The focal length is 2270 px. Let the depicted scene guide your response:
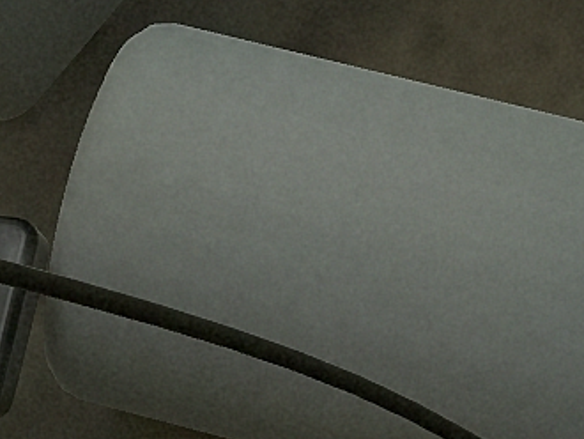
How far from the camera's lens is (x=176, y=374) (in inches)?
24.17

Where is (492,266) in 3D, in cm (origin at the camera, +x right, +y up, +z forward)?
(5.2, -1.2, 59.2)

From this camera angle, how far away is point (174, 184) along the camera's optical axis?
1.969 feet

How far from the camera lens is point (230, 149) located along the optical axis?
23.75 inches

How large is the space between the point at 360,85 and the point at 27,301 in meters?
0.109

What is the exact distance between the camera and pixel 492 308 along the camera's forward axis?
0.591 metres

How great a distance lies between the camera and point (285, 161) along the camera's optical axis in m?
0.602

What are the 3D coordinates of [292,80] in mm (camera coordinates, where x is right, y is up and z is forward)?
(0, 38, 621)

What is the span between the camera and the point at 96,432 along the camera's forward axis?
2.304ft

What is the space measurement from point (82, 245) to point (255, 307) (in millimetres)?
49

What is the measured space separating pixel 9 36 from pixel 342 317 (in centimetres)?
13.4

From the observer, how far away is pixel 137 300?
515 millimetres

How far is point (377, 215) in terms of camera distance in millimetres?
596

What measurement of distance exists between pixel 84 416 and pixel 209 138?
0.445ft

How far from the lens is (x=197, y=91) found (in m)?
0.613

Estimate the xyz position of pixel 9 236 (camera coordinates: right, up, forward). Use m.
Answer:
(-0.074, -0.004, 0.598)

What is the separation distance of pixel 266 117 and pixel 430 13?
12.8cm

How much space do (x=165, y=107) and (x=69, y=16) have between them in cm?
8.8
